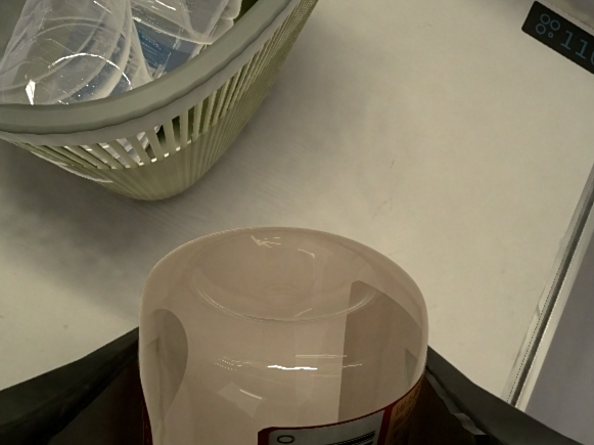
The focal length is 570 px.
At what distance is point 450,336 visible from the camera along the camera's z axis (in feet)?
1.571

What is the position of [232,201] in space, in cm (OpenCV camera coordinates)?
(-5.1, -1.7, 46.2)

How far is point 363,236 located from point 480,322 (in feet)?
0.408

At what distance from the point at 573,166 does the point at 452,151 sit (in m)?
0.116

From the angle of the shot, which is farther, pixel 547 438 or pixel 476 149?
pixel 476 149

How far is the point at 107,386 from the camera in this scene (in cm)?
10.1

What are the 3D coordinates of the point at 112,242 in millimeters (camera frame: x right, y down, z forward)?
(-141, 16, 444)

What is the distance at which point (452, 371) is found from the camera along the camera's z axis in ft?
0.367

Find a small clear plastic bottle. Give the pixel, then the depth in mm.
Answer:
(306, 410), 92 mm

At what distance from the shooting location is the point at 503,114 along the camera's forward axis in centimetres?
50.8

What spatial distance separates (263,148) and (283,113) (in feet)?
0.115

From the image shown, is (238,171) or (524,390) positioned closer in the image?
(238,171)

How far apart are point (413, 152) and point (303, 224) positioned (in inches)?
4.53

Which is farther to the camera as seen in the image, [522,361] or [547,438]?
[522,361]

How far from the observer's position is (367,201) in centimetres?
48.0

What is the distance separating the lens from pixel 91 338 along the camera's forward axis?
0.434 meters

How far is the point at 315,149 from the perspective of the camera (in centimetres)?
47.8

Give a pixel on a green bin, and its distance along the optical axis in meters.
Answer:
[194,131], 0.237 meters

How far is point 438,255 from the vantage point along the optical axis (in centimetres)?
48.5
